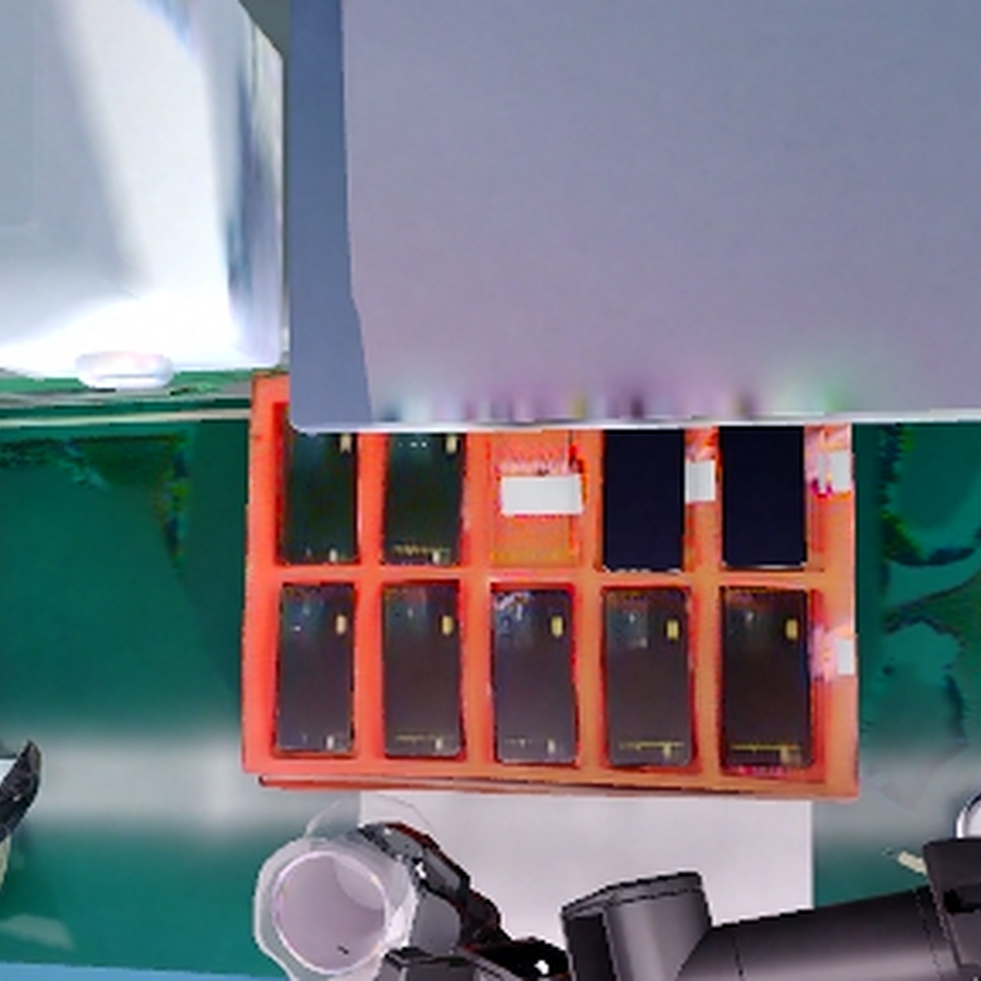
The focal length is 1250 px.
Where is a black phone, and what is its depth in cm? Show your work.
Position in the image: (757, 481)
Edges: (722, 497), (807, 497)
Apparent size = 807 - 722 = 85 px
Physical size ~ 7.5 cm
Distance from the camera = focal length * physical size / apparent size = 1250 * 7.5 / 85 = 110.3 cm
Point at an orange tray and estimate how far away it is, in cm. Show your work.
Position in the image: (526, 481)
Edges: (245, 573), (854, 598)
Apparent size = sqrt((854 - 245)**2 + (598 - 573)**2) = 610 px
Physical size ~ 56.9 cm
Distance from the camera = focal length * physical size / apparent size = 1250 * 56.9 / 610 = 116.6 cm
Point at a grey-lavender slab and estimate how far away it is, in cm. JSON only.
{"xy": [328, 304], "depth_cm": 72.1}
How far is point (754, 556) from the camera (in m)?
1.142
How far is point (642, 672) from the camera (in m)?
1.147
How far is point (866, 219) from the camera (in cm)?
65.6
